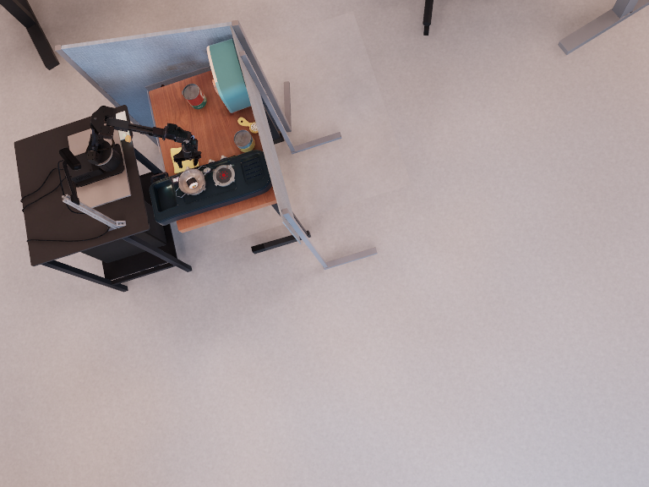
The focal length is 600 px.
What is the depth value of the silver metal bowl at x=183, y=177, in feet?
7.1 feet

Camera distance of the red tomato sauce can at x=200, y=101, in feet?
7.3 feet

The red tomato sauce can at x=200, y=101 and pixel x=302, y=290: distance, in feet?
3.3 feet

Range to pixel x=324, y=47, in feet?
10.1 feet

Which is the more distant of pixel x=202, y=155 and pixel x=302, y=290?
pixel x=302, y=290

